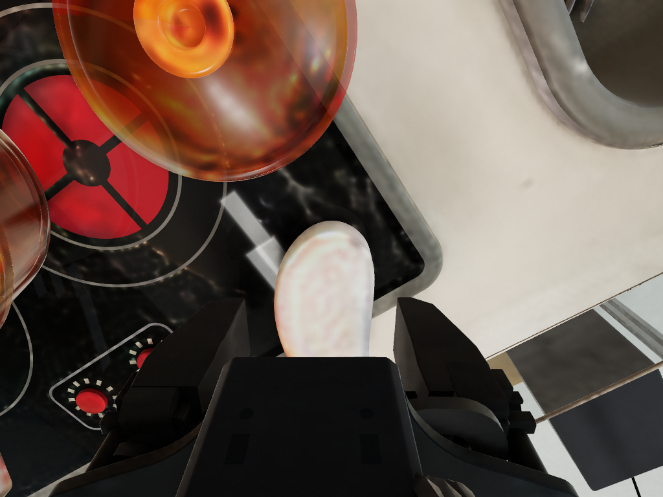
Question: Give the horizontal offset in the image from the fingertips to point <40, 74>. Roughly is fine.
Answer: For point <40, 74>: 0.08 m to the left.

Question: Give the horizontal offset in the image from the fingertips to point <436, 287>. Roughly is fine.
Answer: For point <436, 287>: 0.04 m to the right.

Question: Give the horizontal offset in the image from the fingertips to point <521, 76>. Roughly is fine.
Answer: For point <521, 76>: 0.06 m to the right.

Question: How far ahead, along the approach direction, is point <521, 76> from the gripper fingers? Roughly is fine.
Answer: Around 0.02 m to go.

Question: how far ahead of the gripper tips is point <436, 287> along its axis
Roughly is fine.
Answer: 0.02 m forward.

Question: What's the distance to point <40, 74> from the camera position? Roughly is fine.
Answer: About 0.12 m.

